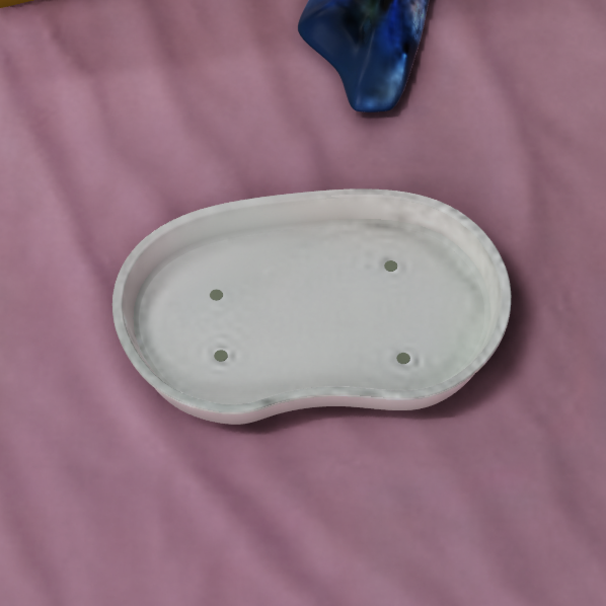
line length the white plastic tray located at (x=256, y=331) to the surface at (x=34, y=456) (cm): 10.9
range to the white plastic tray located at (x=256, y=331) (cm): 118.5
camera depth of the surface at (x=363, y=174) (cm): 124.0
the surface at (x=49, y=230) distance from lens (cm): 122.4
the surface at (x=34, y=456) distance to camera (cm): 116.0
